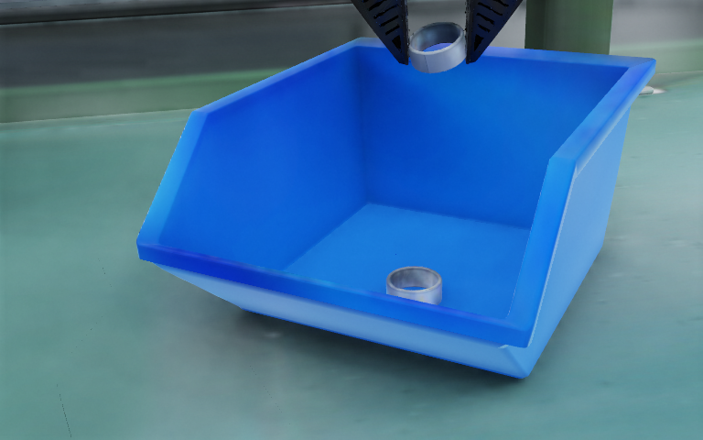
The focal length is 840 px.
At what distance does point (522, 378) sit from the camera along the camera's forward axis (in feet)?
0.773

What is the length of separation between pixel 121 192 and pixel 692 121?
0.290 m

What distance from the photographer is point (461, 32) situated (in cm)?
25.7

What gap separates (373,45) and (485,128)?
5.5 centimetres

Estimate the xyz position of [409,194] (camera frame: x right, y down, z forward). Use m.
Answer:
(0.023, -0.010, 0.338)

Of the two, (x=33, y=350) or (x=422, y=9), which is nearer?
(x=33, y=350)

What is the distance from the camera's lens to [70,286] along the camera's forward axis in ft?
0.976

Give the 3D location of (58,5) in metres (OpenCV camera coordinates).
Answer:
(-0.292, -0.213, 0.840)

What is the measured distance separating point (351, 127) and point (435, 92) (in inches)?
1.42

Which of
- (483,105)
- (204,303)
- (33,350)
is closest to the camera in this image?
(33,350)

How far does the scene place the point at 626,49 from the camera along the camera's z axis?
651mm

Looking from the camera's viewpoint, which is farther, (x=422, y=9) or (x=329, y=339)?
(x=422, y=9)

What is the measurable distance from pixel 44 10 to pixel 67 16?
0.022 meters

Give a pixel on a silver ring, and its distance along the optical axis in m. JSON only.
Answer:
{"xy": [423, 60], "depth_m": 0.256}

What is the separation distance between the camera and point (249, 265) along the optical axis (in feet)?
0.740

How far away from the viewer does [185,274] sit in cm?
23.9

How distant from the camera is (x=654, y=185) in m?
0.362

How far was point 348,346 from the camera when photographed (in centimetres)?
25.5
